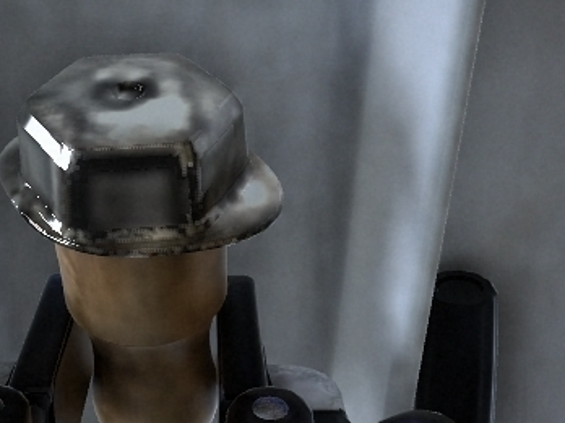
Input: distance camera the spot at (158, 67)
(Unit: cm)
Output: 12.2cm
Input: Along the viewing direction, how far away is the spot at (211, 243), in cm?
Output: 11.1cm
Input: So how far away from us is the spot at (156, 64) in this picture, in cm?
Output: 12.2cm
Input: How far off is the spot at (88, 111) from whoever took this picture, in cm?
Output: 11.1cm
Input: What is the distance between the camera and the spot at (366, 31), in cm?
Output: 15.3cm
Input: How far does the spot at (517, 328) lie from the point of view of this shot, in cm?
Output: 19.1cm
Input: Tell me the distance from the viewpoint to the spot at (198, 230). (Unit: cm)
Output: 11.2cm
